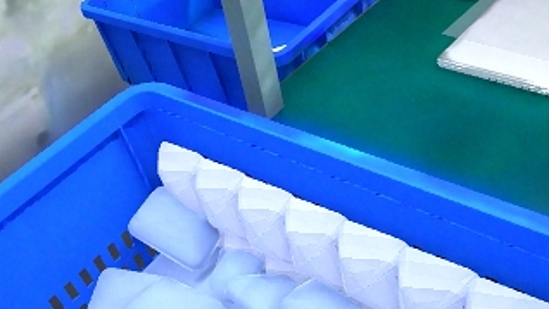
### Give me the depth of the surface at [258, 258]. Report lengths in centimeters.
As far as I can tell, the surface at [258, 258] is 73.1 cm from the camera.

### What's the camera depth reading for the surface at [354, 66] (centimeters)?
Looking through the camera, the surface at [354, 66] is about 89.2 cm away.

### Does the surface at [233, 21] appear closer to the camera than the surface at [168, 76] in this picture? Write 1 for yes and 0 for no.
1

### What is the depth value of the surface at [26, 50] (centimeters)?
From where the picture was taken, the surface at [26, 50] is about 189.5 cm away.

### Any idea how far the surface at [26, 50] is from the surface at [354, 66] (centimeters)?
The straight-line distance between the surface at [26, 50] and the surface at [354, 66] is 133.8 cm.

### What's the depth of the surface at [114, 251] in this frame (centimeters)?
From the viewpoint of this photo, the surface at [114, 251] is 177.3 cm away.

